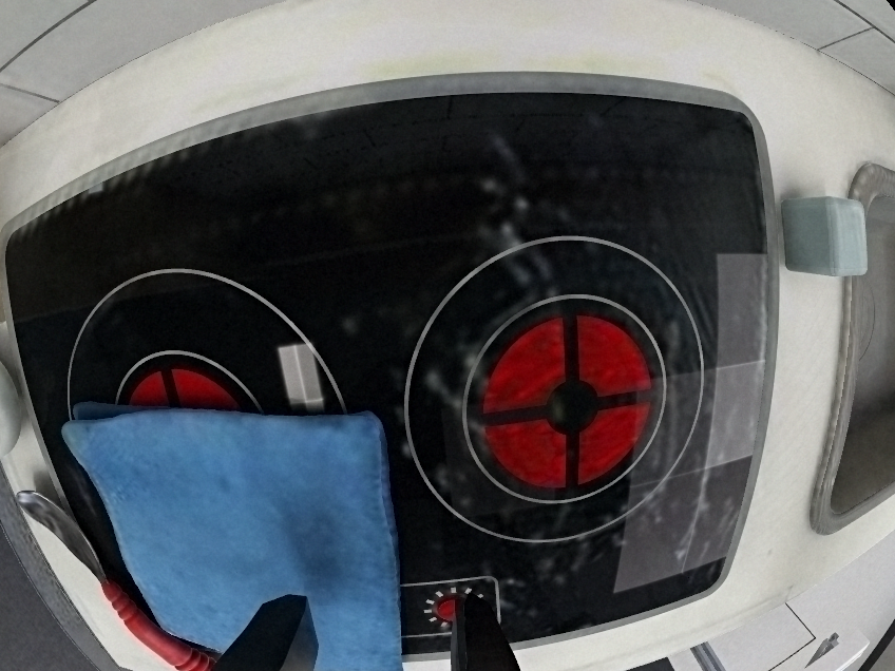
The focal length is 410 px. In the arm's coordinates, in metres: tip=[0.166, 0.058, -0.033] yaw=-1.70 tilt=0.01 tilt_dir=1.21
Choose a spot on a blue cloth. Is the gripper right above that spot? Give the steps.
Blue cloth: at (243, 541)
Where the gripper would land: (382, 593)
Error right in the image ≈ -0.043 m
Error up in the image ≈ 0.018 m
Image right, in the arm's axes = (cos(yaw), sin(yaw)) = (cos(-1.70), sin(-1.70)) = (-0.129, -0.992)
Image up, in the arm's axes = (-sin(yaw), cos(yaw)) = (0.992, -0.129)
Move = error right * image right + error up * image up = -0.043 * (-0.129, -0.992) + 0.018 * (0.992, -0.129) = (0.023, 0.040) m
New position = tip + move = (0.166, 0.058) + (0.023, 0.040) = (0.189, 0.098) m
Length of the move = sqrt(0.023^2 + 0.040^2) = 0.046 m
Lined up (within 0.02 m)? 0.046 >= 0.02, so no
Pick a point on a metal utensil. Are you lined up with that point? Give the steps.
Metal utensil: at (191, 658)
Where the gripper would land: (382, 593)
Error right in the image ≈ -0.087 m
Error up in the image ≈ -0.056 m
Image right, in the arm's axes = (cos(yaw), sin(yaw)) = (cos(-1.70), sin(-1.70)) = (-0.129, -0.992)
Image up, in the arm's axes = (-sin(yaw), cos(yaw)) = (0.992, -0.129)
Move = error right * image right + error up * image up = -0.087 * (-0.129, -0.992) + (-0.056) * (0.992, -0.129) = (-0.044, 0.094) m
New position = tip + move = (0.166, 0.058) + (-0.044, 0.094) = (0.122, 0.152) m
Length of the move = sqrt((-0.044)^2 + 0.094^2) = 0.104 m
Lined up (within 0.02 m)? 0.104 >= 0.02, so no
